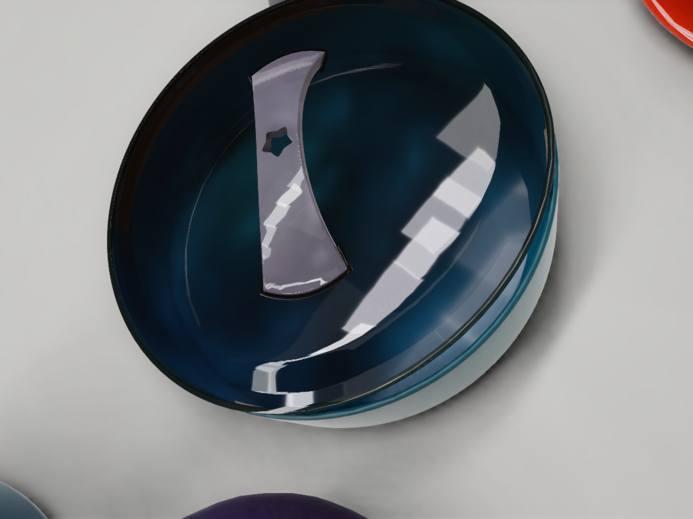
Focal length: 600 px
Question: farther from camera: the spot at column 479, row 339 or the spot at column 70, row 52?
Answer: The spot at column 70, row 52.

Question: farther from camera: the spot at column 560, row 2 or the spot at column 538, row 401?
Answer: The spot at column 560, row 2.

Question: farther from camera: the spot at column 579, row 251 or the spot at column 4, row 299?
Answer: The spot at column 4, row 299.

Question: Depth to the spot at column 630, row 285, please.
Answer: Approximately 5.5 in.

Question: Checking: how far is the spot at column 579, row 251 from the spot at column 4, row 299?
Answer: Approximately 7.1 in.

